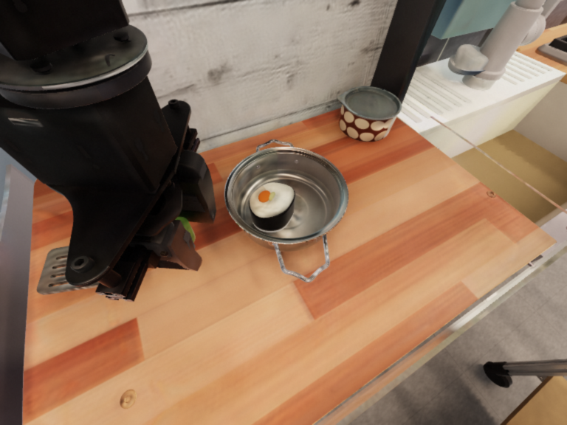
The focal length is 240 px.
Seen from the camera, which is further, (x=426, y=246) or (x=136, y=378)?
(x=426, y=246)

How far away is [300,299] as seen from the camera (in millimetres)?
174

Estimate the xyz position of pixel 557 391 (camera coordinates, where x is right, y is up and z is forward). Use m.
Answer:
(0.497, -0.326, 0.438)

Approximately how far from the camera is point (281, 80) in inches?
9.33

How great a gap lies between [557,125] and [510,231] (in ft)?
1.189

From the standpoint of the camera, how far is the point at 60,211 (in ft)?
0.693

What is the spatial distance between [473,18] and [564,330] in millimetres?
848

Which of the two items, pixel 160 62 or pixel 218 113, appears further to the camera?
pixel 218 113

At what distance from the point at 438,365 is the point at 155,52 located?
81.4 centimetres

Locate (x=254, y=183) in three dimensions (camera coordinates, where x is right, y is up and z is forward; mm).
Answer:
(-28, 28, 230)

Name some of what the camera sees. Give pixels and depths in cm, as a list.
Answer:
- silver metal pot [330,189]: 21.7 cm

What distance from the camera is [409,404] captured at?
558 mm

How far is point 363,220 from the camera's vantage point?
0.699ft

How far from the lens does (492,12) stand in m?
0.306

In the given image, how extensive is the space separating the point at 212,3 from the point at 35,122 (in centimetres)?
15.7

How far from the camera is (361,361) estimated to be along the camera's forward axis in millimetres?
154

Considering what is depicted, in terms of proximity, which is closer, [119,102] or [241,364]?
[119,102]

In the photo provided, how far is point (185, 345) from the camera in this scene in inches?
6.15
